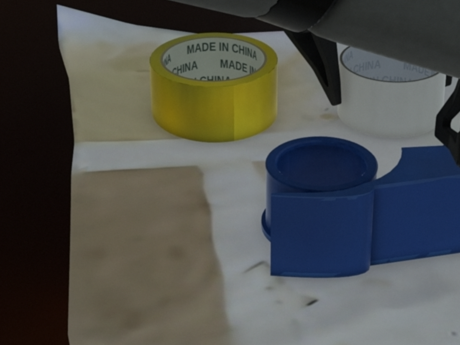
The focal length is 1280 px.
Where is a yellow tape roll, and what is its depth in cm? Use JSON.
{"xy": [197, 93], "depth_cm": 92.4}
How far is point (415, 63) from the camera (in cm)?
53.1
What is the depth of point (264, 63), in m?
0.955
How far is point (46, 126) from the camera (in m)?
2.020
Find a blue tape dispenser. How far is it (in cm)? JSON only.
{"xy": [310, 192], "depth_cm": 79.1}
